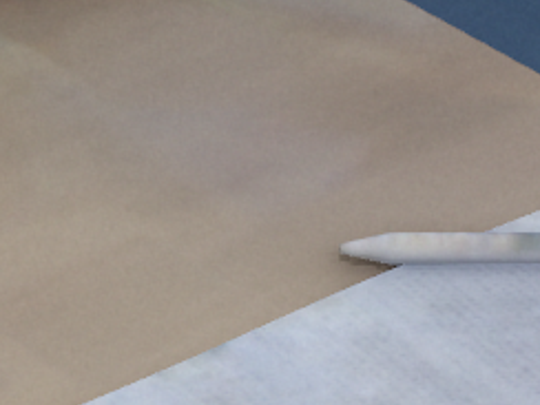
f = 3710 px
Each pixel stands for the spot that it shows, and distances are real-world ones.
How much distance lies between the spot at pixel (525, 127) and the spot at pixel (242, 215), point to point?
Approximately 0.15 m.
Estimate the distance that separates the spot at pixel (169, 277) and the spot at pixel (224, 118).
Approximately 0.14 m.
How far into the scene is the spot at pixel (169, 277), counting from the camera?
Approximately 1.53 m.
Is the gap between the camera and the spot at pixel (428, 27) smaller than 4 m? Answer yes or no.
Yes.
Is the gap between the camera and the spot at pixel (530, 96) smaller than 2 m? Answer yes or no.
Yes.
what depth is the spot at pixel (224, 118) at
Approximately 1.65 m.
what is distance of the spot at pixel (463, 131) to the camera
Approximately 1.65 m.
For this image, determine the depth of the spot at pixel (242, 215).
Approximately 1.58 m.
